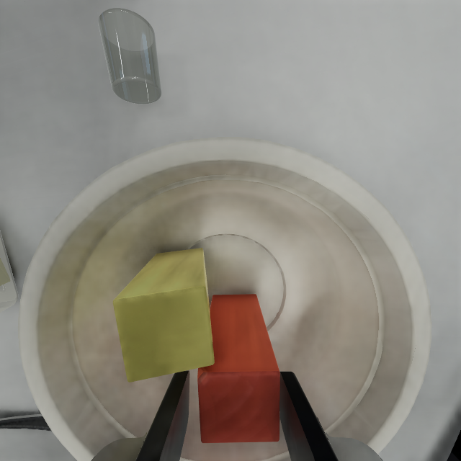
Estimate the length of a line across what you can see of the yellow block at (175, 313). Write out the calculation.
Physical span ≈ 2.9 cm
Edge pixels: (116, 321), (209, 309)
Apparent span = √((209 − 116)² + (321 − 309)²) = 94 px
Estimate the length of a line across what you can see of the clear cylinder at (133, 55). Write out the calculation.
Physical span ≈ 2.6 cm
Edge pixels: (106, 61), (156, 50)
Apparent span = √((156 − 106)² + (61 − 50)²) = 51 px
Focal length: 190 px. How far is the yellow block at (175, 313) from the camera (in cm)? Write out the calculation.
Depth = focal length × physical span / apparent span = 190 × 2.9 / 94 = 5.9 cm
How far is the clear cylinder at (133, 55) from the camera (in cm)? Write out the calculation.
Depth = focal length × physical span / apparent span = 190 × 2.6 / 51 = 9.7 cm
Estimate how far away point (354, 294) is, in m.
0.10
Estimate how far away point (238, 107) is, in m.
0.12
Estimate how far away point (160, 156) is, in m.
0.06
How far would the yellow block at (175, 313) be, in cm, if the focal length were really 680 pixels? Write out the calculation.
Depth = focal length × physical span / apparent span = 680 × 2.9 / 94 = 21.0 cm
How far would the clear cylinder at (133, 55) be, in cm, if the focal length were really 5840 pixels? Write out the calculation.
Depth = focal length × physical span / apparent span = 5840 × 2.6 / 51 = 297.7 cm
